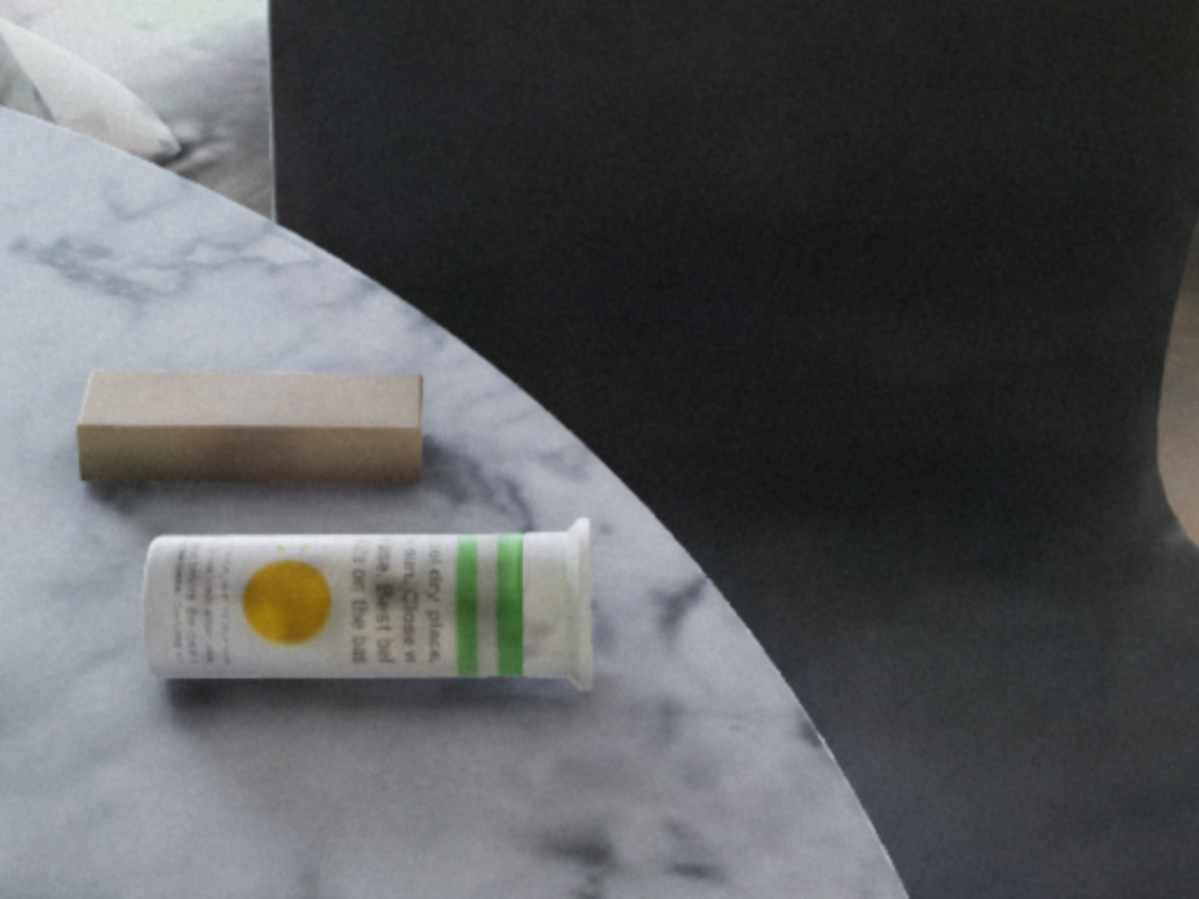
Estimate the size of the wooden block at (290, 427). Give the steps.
Physical size ≈ 7.6 cm
Edges: (76, 427), (422, 427)
Apparent size = 422 - 76 = 346 px
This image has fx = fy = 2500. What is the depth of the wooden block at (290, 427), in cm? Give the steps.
Depth = focal length × physical size / apparent size = 2500 × 7.6 / 346 = 54.9 cm
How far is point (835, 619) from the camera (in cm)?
104.3
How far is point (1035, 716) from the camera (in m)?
0.96
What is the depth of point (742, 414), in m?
1.13
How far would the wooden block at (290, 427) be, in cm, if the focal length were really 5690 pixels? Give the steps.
Depth = focal length × physical size / apparent size = 5690 × 7.6 / 346 = 125.0 cm
